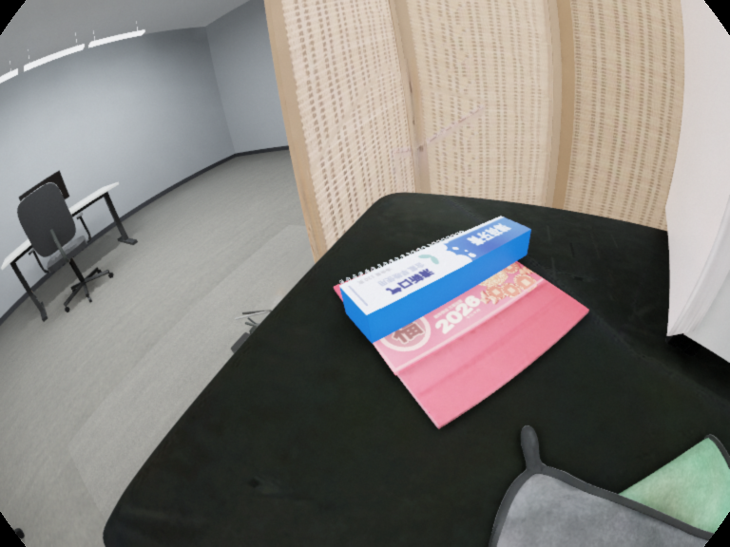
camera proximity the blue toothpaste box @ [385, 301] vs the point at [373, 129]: the blue toothpaste box @ [385, 301]
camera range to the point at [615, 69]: 50.7 cm
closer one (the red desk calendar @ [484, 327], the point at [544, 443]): the point at [544, 443]
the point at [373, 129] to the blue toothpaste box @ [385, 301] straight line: 52.3 cm
